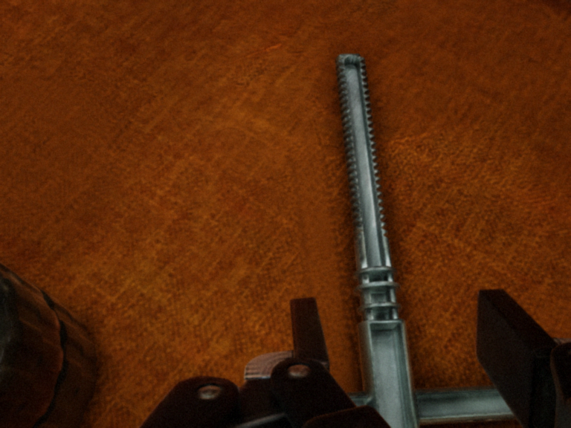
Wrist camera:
Distance between end-effector fingertips and the point at (219, 328)? Report lengths in centimeters. Roughly is fine. Say it as you would aloud.
Seven centimetres.
Which direction along each gripper axis, and how far, to get the fingertips on the point at (56, 171)? Report lengths in centimeters. Roughly is fine. Say it as you would aloud.
Left: twelve centimetres, up: three centimetres, forward: eight centimetres.
Determine if the end effector, advanced 6 centimetres along its pointing direction, would still be short of the point at (465, 290). Return a boolean.
False
Side offset from my fingertips to the point at (465, 290)? Report lengths in centimeters. Roughly is fine. Say it as you would aloud.
Right: four centimetres.
